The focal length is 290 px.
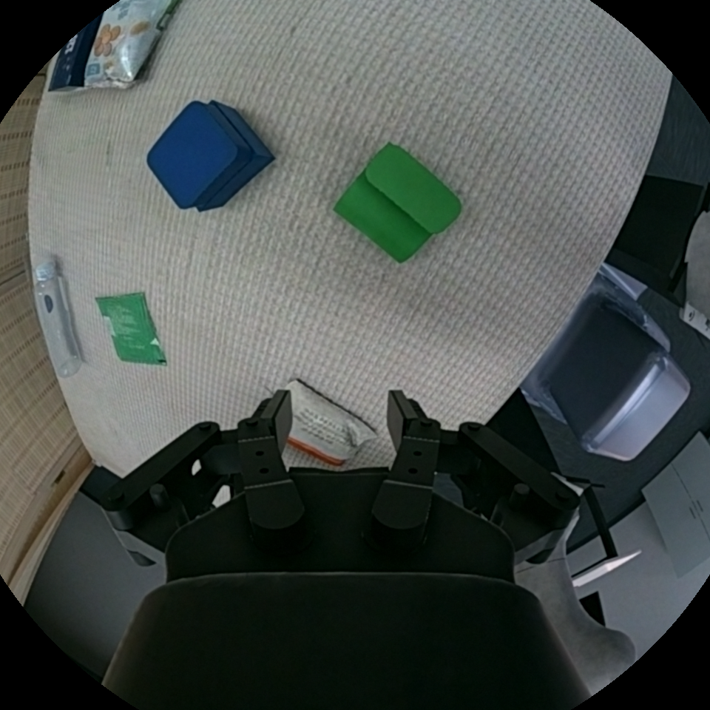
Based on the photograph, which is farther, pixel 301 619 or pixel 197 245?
pixel 197 245

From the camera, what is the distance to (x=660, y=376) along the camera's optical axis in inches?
9.53

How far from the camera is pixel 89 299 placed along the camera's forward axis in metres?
0.266

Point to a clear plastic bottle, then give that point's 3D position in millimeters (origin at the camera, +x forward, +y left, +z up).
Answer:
(52,294), at (226, 399, 76)

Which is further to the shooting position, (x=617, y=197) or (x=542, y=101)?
(x=617, y=197)

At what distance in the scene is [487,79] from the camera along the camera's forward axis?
132 millimetres

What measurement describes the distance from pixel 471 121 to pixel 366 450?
368mm

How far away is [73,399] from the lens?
15.74 inches

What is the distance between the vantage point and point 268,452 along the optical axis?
0.260 feet

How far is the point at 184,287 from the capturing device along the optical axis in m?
0.252

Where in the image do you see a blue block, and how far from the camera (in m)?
(197, 144), 0.131 m

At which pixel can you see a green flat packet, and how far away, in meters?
[115,312], 0.268 meters

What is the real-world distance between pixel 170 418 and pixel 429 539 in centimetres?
43.5

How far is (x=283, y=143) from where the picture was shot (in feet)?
0.583

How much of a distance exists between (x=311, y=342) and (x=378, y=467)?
202 mm

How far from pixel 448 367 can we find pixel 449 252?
4.50 inches

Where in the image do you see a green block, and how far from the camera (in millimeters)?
(373, 206), 171 millimeters

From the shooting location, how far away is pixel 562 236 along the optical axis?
7.65 inches

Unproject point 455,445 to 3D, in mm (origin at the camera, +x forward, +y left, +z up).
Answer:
(102, -38, -35)

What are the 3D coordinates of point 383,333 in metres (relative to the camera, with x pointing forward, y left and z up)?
(0.264, -0.026, 0.020)

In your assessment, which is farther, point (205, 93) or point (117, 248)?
point (117, 248)
